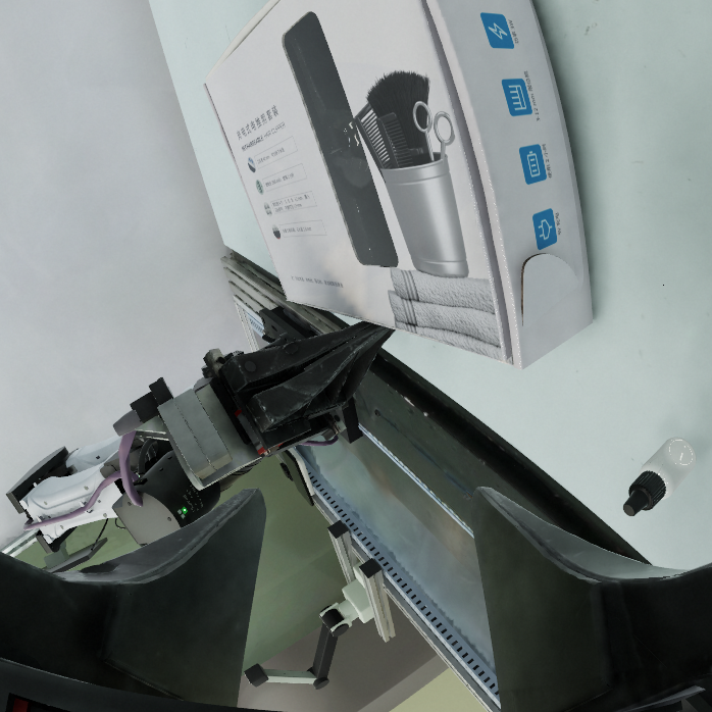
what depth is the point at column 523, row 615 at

9.3 centimetres

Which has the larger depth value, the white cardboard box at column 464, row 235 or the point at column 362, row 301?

the point at column 362, row 301

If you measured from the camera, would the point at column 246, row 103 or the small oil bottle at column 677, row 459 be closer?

the small oil bottle at column 677, row 459

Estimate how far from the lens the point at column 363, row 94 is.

20.9 centimetres

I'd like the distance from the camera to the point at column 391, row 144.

21.3 centimetres

